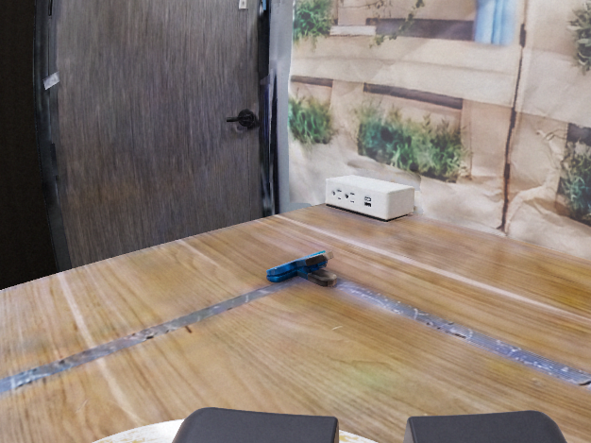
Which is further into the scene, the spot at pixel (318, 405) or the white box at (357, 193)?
The more distant is the white box at (357, 193).
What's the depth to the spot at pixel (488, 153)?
20.5 inches or so.
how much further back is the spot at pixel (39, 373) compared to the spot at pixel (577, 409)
Depth difference is 2.8 inches.
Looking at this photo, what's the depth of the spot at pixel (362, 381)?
Looks like 10.9 inches.
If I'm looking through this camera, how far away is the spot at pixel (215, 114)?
77.0 inches or so.
